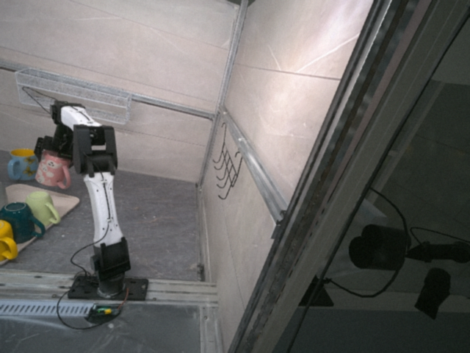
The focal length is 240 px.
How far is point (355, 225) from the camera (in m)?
1.49
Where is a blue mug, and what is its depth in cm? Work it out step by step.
Location: (22, 170)
Edge pixels: (22, 148), (22, 180)
Size in pixels = 180 − 148 = 32 px
Real size ≈ 14.1 cm
Depth = focal length × real size / size in pixels = 240 × 14.1 / 32 = 105.8 cm
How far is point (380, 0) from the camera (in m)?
0.25
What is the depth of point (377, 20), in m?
0.24
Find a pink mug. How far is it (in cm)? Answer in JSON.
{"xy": [52, 171], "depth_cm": 85.7}
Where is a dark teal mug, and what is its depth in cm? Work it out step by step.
Location: (20, 223)
Edge pixels: (9, 202), (32, 238)
Size in pixels = √((32 − 9)² + (238 − 202)²) = 43 px
Real size ≈ 12.9 cm
Depth = focal length × real size / size in pixels = 240 × 12.9 / 43 = 72.0 cm
